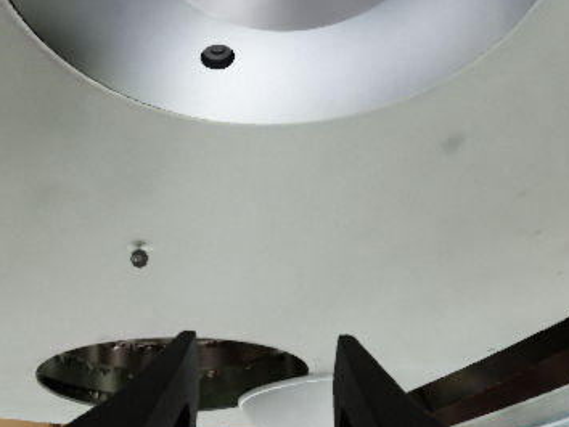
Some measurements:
Range to the spot at (333, 26) in cm? Round it.

approximately 12 centimeters

Range to the spot at (277, 175) in cm? Round it.

approximately 17 centimeters

Range to the spot at (532, 370) in cm? Round it.

approximately 61 centimeters

Range to the spot at (463, 402) in cm? Round it.

approximately 53 centimeters

Range to the spot at (452, 5) in cm? Round it.

approximately 11 centimeters

Range to the spot at (283, 398) in cm? Round it.

approximately 35 centimeters

